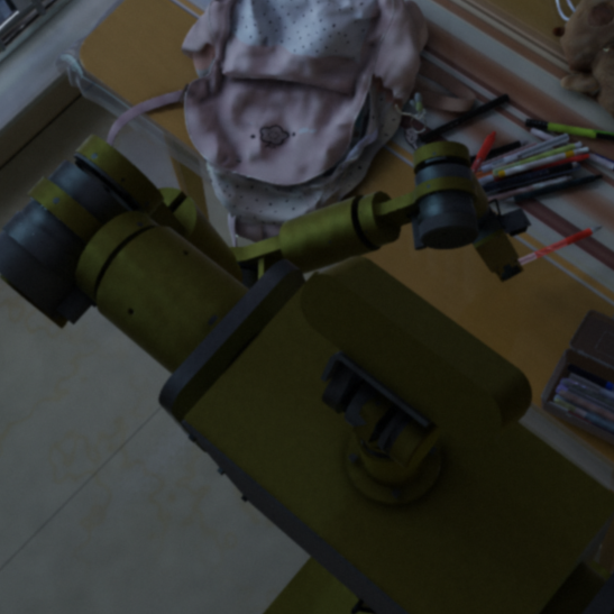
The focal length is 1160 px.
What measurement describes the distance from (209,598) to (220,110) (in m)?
1.013

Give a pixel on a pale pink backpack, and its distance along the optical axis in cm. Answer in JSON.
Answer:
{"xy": [255, 49], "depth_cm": 173.7}

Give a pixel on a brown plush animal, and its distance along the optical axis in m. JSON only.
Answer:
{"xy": [605, 48], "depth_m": 1.680}

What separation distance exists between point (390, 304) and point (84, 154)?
0.459 metres

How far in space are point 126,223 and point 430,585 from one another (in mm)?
429

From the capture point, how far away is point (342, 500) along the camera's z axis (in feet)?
2.849

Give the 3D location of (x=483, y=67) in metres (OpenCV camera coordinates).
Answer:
(0.271, -0.368, 1.772)

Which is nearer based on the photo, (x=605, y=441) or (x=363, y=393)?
(x=363, y=393)

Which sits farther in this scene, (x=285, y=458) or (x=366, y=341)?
(x=285, y=458)

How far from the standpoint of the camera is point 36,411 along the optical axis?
2480mm

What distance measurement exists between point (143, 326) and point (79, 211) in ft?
0.415

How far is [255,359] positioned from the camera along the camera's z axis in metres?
0.920

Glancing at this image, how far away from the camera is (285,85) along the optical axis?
5.765 feet

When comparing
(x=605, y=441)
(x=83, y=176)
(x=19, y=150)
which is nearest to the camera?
(x=83, y=176)

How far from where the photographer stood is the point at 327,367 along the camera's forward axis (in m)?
0.750

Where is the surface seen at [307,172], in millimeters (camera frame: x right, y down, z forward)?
(0, -199, 1701)

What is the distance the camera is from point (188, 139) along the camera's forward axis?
1.798 m

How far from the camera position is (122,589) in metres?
2.312

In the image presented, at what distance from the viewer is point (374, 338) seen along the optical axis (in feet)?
2.377
